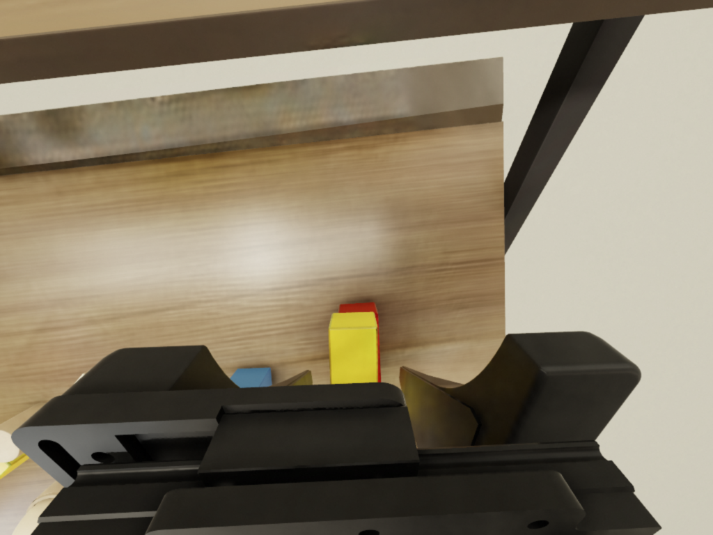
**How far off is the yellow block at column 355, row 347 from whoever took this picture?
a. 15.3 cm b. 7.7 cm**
a

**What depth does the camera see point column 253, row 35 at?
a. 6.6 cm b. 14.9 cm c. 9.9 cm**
a

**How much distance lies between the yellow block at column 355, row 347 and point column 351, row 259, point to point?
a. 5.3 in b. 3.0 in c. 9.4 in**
b

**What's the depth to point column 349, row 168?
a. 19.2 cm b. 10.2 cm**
a

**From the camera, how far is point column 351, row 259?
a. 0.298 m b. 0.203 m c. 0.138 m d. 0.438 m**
b

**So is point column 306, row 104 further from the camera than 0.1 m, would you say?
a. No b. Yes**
b

